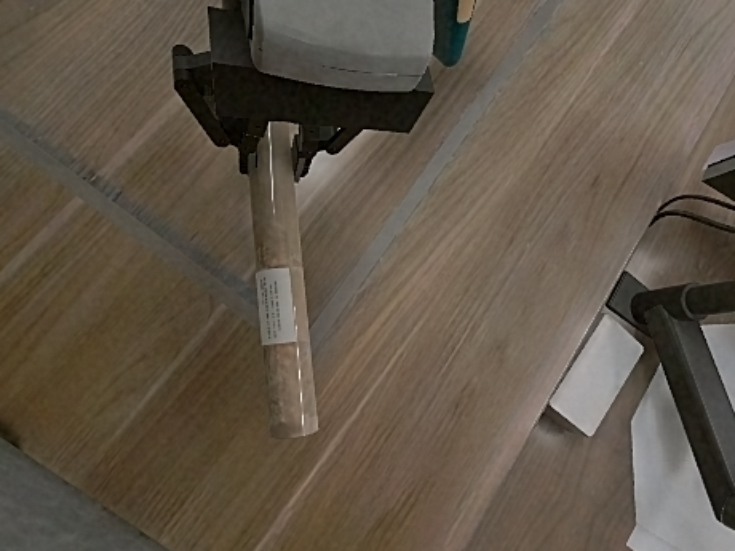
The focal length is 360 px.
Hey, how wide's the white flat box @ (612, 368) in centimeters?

6.8 centimetres

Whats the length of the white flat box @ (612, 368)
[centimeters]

13.8 centimetres

